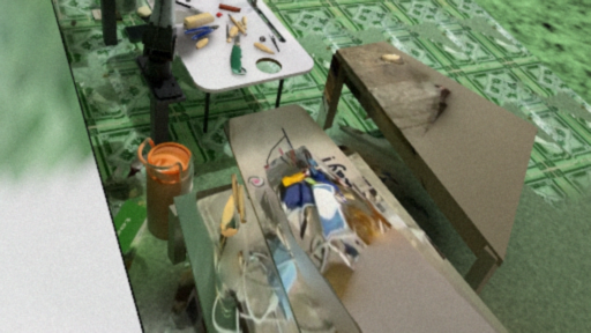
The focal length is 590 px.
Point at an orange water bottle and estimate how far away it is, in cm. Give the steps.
Location: (159, 198)
Edge pixels: (146, 190), (192, 184)
Span in pixels = √((192 - 146)² + (190 - 184)²) = 46 px
Actual span ≈ 11.4 cm
Depth = focal length · actual span / span in pixels = 590 · 11.4 / 46 = 146.2 cm
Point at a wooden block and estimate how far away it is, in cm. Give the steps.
Location: (206, 16)
Edge pixels: (183, 24), (213, 16)
Span in pixels = √((213 - 183)² + (24 - 16)²) = 31 px
Actual span ≈ 10.1 cm
Depth = focal length · actual span / span in pixels = 590 · 10.1 / 31 = 192.2 cm
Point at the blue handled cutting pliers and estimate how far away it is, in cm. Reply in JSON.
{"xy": [210, 29], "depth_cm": 185.0}
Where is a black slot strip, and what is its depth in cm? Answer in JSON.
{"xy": [262, 15], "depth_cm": 197.5}
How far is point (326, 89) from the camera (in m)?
1.910
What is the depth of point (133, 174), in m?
1.725
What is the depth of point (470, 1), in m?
2.861
